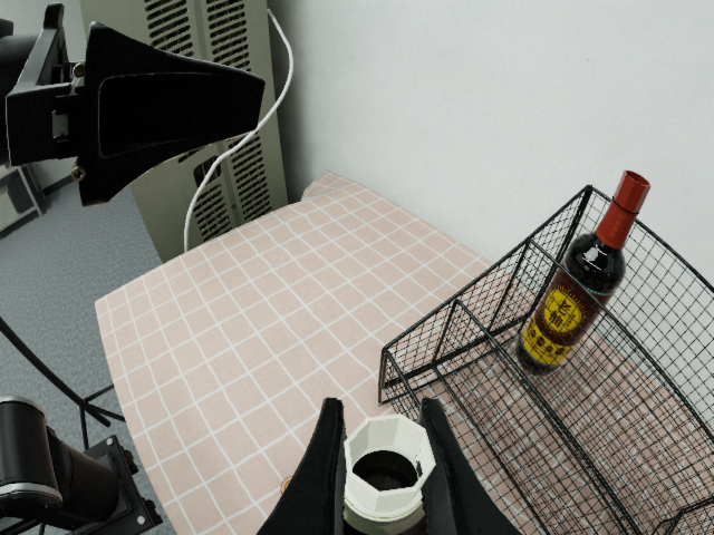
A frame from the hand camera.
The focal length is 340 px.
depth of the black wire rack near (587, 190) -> 273 mm
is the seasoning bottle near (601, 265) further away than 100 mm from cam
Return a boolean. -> True
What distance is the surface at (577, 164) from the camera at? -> 346 mm
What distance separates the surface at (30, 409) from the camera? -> 174 mm
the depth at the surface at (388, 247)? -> 558 mm
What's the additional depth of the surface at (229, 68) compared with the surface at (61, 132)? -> 35 mm
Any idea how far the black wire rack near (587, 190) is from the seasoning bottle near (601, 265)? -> 90 mm
